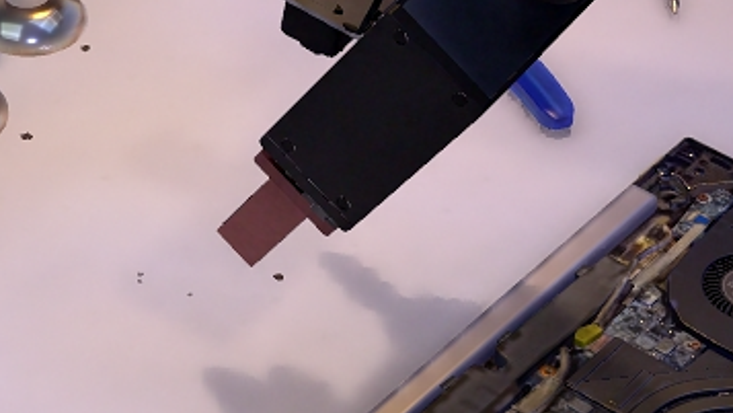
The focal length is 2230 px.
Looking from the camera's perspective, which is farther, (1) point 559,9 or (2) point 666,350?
(2) point 666,350

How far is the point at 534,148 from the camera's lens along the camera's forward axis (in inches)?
38.21

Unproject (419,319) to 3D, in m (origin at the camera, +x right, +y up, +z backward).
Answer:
(0.021, -0.045, -0.886)

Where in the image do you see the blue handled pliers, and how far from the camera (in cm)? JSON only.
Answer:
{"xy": [557, 107], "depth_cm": 97.7}

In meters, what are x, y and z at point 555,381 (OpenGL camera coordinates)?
(0.071, -0.065, -0.840)

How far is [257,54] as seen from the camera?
101.3cm

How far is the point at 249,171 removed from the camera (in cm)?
95.0

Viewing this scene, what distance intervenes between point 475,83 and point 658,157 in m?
0.29

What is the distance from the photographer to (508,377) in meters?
0.84

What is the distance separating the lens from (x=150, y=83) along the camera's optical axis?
99.4 centimetres

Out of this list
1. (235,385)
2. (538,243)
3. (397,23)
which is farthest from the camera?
(538,243)

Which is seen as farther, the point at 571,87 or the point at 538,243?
the point at 571,87

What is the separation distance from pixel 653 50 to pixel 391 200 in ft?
0.54

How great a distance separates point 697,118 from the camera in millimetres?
992

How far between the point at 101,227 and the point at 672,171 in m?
0.24

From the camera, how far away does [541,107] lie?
97.7cm

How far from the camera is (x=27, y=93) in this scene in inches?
38.74

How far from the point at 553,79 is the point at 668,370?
0.19 metres
